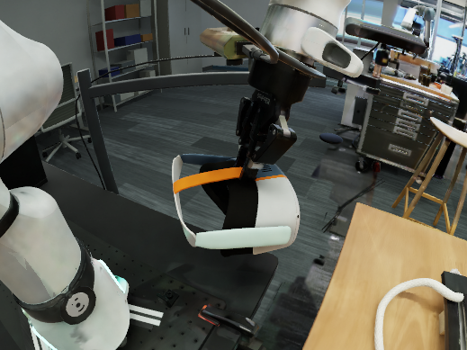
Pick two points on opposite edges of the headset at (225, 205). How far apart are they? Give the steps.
True size: about 17.0 cm
Edges: (175, 205), (298, 205)
Size in pixels = 298 - 175 = 123 px
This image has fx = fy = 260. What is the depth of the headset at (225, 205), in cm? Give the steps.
Depth = focal length * true size / size in pixels = 260 * 17.0 / 123 = 35.9 cm
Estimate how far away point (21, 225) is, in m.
0.162
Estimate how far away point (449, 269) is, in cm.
49.1
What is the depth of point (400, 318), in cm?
40.8
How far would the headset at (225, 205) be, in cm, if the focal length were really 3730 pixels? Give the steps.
Depth = focal length * true size / size in pixels = 3730 * 17.0 / 123 = 515.5 cm
